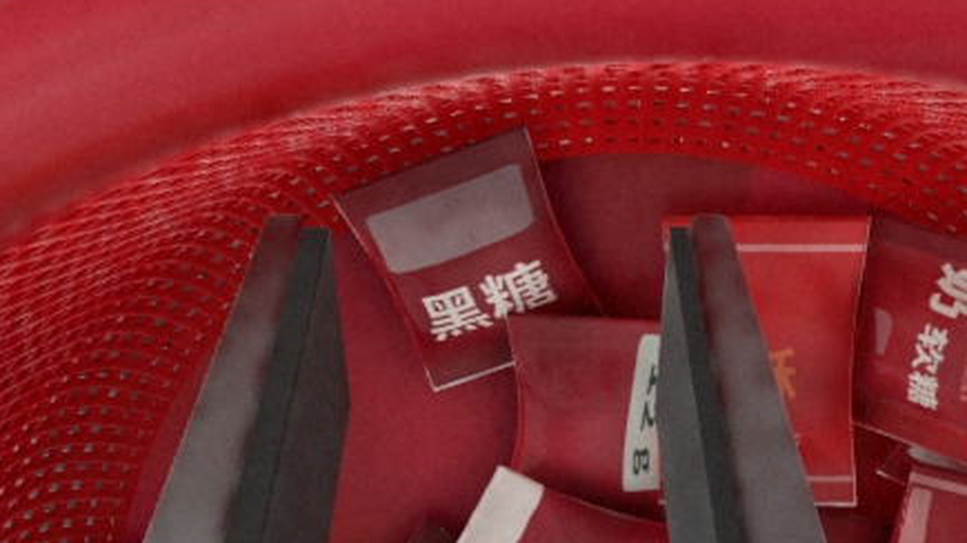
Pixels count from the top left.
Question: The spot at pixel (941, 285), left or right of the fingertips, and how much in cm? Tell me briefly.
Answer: Best guess: 8.3 centimeters to the right.

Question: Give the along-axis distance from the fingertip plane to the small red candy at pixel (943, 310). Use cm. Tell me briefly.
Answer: Looks like 6.9 centimeters.

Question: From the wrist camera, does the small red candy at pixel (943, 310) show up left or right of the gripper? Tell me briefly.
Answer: The small red candy at pixel (943, 310)? right.

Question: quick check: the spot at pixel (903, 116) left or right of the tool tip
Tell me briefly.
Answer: Right, no doubt.

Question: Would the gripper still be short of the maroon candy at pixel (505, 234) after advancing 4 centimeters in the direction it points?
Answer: Yes.

